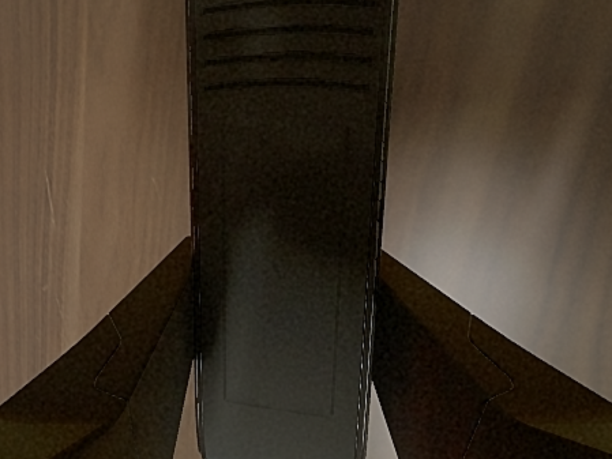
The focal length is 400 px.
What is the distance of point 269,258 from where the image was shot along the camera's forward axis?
7.9 cm

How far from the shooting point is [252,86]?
0.067 m

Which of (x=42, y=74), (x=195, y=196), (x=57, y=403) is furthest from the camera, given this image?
(x=42, y=74)

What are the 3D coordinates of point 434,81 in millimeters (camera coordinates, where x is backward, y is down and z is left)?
(-133, -50, -41)

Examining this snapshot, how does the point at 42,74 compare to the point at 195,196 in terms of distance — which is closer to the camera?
the point at 195,196

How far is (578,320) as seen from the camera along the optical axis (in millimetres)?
147

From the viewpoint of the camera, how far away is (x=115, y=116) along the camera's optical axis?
0.169 meters

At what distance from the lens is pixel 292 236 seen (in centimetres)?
7.7

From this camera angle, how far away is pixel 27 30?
16.7 cm

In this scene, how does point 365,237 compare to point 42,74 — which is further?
point 42,74

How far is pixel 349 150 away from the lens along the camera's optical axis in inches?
2.78

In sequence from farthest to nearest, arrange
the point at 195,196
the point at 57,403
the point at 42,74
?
the point at 42,74 → the point at 195,196 → the point at 57,403

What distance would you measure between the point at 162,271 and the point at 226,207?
0.063 feet

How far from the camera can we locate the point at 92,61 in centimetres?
16.3

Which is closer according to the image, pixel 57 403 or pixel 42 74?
pixel 57 403

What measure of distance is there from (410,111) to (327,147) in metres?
0.078

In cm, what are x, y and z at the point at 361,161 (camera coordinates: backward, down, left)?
(-7.1, -1.3, -0.9)

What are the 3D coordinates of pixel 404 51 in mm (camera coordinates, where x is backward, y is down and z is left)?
(-132, -61, -31)

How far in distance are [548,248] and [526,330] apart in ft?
0.096

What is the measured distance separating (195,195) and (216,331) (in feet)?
0.096

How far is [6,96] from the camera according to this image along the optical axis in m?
0.183

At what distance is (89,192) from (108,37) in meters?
0.078

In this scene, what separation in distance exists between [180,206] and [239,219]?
0.108m
